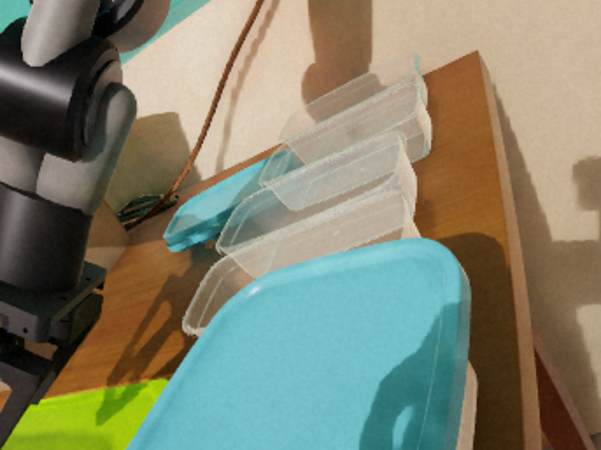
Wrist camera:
Along the camera's viewing axis, the point at (377,342) is 159 millimeters out.
Given the small clear plastic container at (319,188) and the point at (158,107), the farther one from the lens is the point at (158,107).
Checking the point at (172,270) against the point at (84,333), the one with less depth is the point at (84,333).
The point at (212,349) and the small clear plastic container at (319,188) sit about 192 millimeters from each other.
The estimated depth of the point at (212,349) from the camera is 209 millimeters.
